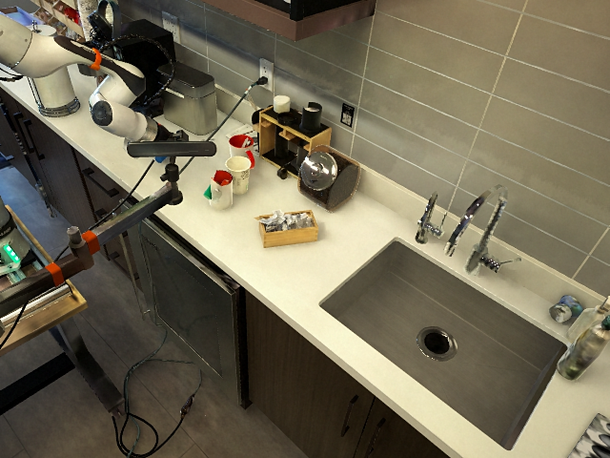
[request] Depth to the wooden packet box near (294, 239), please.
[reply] Maybe 146 centimeters.
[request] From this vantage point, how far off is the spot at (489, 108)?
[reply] About 124 centimeters.
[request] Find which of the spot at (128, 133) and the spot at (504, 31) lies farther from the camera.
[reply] My answer is the spot at (128, 133).
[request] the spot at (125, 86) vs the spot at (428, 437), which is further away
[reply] Probably the spot at (125, 86).
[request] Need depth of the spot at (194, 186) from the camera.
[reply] It's roughly 166 centimeters from the lens.
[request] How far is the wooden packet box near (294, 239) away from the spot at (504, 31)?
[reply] About 81 centimeters.
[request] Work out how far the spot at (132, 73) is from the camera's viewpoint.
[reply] It's about 130 centimeters away.
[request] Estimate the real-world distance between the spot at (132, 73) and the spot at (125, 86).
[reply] ~4 centimeters
